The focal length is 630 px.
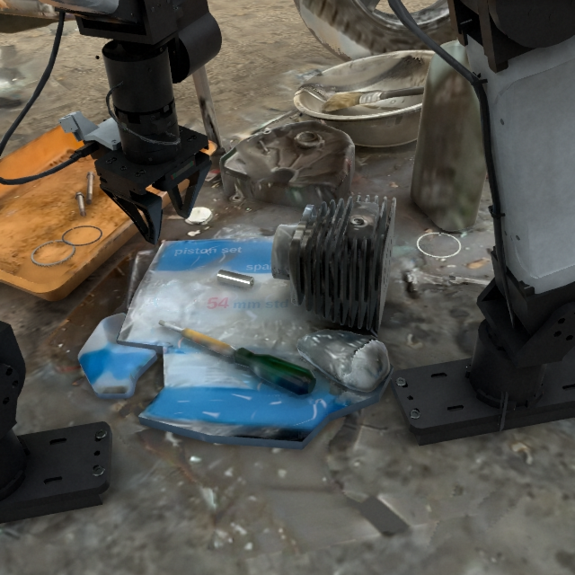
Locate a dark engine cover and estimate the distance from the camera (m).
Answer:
[273, 156], 0.932 m

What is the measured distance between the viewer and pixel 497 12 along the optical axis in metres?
0.32

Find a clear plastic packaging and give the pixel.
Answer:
(349, 356)

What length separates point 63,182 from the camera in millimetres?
964

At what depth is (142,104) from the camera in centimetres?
56.3

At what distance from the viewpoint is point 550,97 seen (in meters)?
0.38

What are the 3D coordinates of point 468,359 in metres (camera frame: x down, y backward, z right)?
(0.070, -0.606, 0.174)

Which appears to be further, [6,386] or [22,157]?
[22,157]

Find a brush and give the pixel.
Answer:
[333, 101]

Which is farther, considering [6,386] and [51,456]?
[51,456]

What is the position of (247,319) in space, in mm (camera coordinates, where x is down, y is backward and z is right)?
(35, -691, -44)

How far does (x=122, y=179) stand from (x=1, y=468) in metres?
0.27

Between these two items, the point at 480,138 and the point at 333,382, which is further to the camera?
the point at 480,138

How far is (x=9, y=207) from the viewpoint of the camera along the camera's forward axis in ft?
3.01

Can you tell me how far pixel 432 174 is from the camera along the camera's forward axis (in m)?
0.81

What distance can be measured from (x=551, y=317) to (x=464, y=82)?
33.3 centimetres

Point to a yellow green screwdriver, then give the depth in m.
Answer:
(270,373), 0.603 m

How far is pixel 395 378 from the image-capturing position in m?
0.59

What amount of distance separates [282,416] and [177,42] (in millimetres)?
357

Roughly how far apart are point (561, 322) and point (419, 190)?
399 mm

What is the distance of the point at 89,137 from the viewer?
0.64 meters
